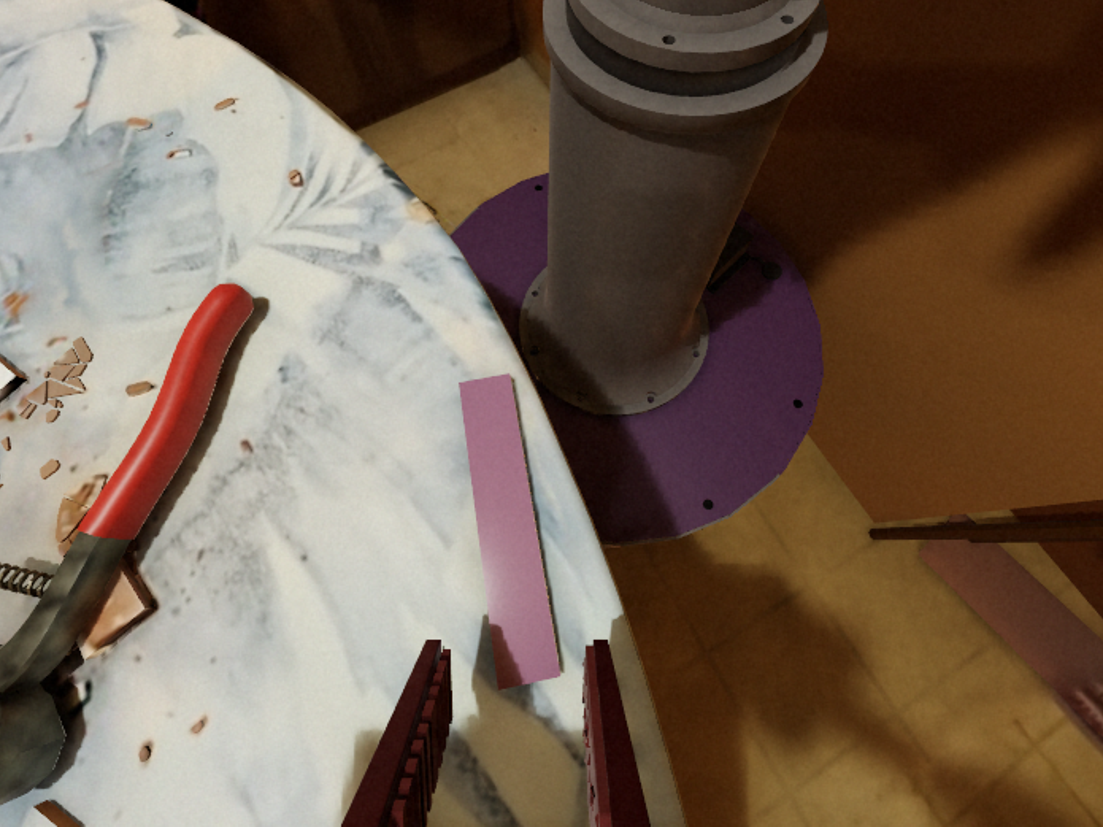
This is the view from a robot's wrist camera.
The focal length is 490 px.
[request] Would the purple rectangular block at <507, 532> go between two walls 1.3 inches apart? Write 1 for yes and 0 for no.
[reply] 1
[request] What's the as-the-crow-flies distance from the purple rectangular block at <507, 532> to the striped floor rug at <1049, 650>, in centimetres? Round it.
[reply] 107 centimetres
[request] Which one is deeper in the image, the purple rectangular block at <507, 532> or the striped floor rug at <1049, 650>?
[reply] The striped floor rug
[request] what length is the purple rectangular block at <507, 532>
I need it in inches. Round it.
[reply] 4 inches
